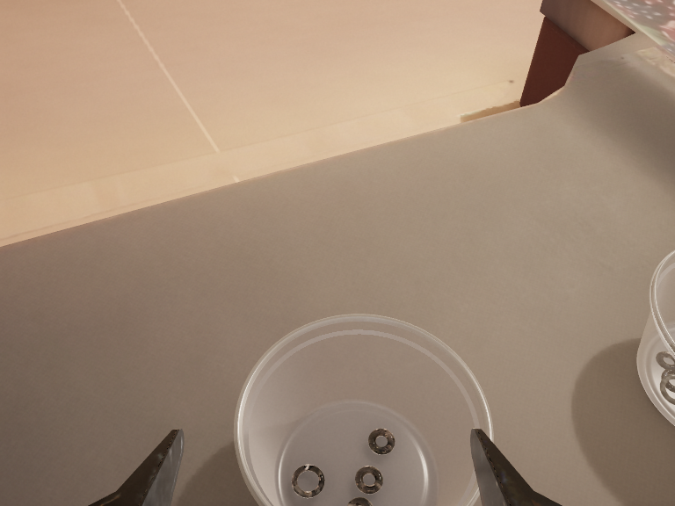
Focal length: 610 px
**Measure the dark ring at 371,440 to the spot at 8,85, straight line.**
779 mm

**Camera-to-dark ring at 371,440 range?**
335 mm

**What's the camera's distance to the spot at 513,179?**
490 mm

